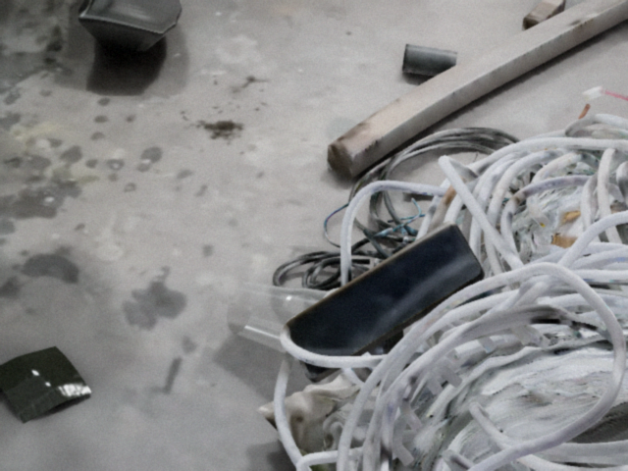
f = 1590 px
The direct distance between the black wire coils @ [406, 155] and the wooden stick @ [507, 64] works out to 0.7 ft.
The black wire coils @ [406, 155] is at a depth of 5.5 ft.
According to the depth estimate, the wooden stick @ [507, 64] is 5.9 ft from the camera.
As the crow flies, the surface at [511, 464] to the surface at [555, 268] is 0.5 ft.
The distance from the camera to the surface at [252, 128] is 5.7 ft.
